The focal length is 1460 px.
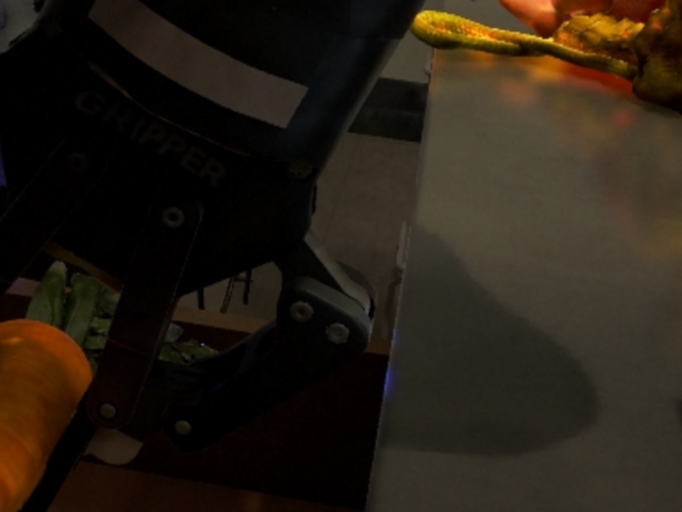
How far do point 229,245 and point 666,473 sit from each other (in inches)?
4.89

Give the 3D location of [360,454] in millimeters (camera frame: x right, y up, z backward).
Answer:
(8, -79, -589)

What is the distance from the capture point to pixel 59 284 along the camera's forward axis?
1.442ft

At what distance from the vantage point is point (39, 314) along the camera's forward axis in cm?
42.7

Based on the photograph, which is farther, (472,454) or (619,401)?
(619,401)

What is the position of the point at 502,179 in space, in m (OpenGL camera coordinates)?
(0.067, 0.032, -0.613)

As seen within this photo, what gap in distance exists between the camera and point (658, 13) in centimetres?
79.8

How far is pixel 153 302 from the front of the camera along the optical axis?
0.342m

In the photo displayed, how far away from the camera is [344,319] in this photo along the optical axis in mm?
344

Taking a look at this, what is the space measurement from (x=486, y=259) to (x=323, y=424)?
0.116m

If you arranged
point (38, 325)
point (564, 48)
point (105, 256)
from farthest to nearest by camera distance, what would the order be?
point (564, 48), point (38, 325), point (105, 256)

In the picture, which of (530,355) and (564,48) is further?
(564,48)

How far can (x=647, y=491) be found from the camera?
0.360 m

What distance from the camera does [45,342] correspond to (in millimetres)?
390

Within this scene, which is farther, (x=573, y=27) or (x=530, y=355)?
(x=573, y=27)

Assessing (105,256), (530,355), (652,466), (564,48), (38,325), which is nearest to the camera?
(105,256)

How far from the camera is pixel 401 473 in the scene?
35.0 cm

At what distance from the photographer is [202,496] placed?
1.932 ft

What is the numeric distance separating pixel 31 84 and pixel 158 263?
51 millimetres

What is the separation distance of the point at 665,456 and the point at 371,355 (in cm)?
20.8

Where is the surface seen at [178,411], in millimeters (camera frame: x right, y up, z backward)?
(-40, -38, -357)

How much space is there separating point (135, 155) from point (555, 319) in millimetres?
177

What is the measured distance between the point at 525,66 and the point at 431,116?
0.168m
